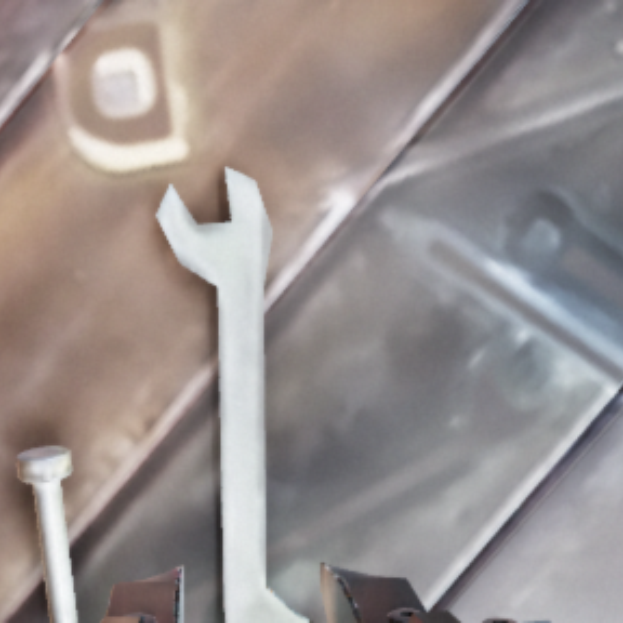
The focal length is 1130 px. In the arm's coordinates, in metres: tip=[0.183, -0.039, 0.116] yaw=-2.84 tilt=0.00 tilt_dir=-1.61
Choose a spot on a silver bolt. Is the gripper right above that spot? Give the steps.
Silver bolt: at (59, 574)
Where the gripper would land: (243, 528)
Offset right in the image ≈ -0.044 m
Offset up in the image ≈ -0.009 m
Image right, in the arm's axes = (cos(yaw), sin(yaw)) = (cos(-2.84), sin(-2.84)) = (-0.955, -0.297)
Image up, in the arm's axes = (-sin(yaw), cos(yaw)) = (0.297, -0.955)
Move = offset right × image right + offset up × image up = -0.044 × (-0.955, -0.297) + (-0.009) × (0.297, -0.955) = (0.039, 0.022) m
New position = tip + move = (0.183, -0.039) + (0.039, 0.022) = (0.222, -0.017) m
Length of the move = √(0.039² + 0.022²) = 0.045 m
Lined up (within 0.02 m)? 0.045 ≥ 0.02, so no
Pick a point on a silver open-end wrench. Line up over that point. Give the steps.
Silver open-end wrench: at (234, 256)
Where the gripper would land: (243, 528)
Offset right in the image ≈ -0.001 m
Offset up in the image ≈ 0.065 m
Image right, in the arm's axes = (cos(yaw), sin(yaw)) = (cos(-2.84), sin(-2.84)) = (-0.955, -0.297)
Image up, in the arm's axes = (-sin(yaw), cos(yaw)) = (0.297, -0.955)
Move = offset right × image right + offset up × image up = -0.001 × (-0.955, -0.297) + 0.065 × (0.297, -0.955) = (0.020, -0.062) m
New position = tip + move = (0.183, -0.039) + (0.020, -0.062) = (0.203, -0.101) m
Length of the move = √(0.020² + (-0.062)²) = 0.065 m
Lined up before moving (within 0.02 m)? 0.065 ≥ 0.02, so no
